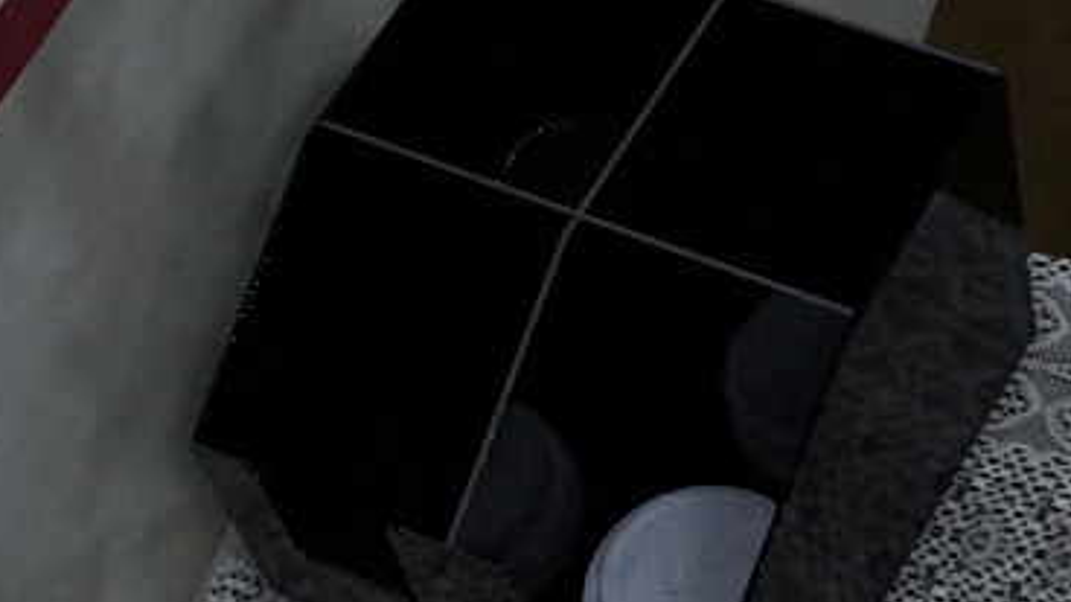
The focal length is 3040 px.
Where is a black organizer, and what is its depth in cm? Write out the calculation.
Position in the image: (452, 458)
Opposite edges: (288, 182), (960, 470)
Size in pixels = √((960 − 288)² + (470 − 182)²) = 731 px
Physical size ≈ 24.8 cm
Depth = focal length × physical size / size in pixels = 3040 × 24.8 / 731 = 103.1 cm
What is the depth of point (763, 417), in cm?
102.5
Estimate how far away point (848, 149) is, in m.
1.06
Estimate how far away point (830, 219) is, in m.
1.10
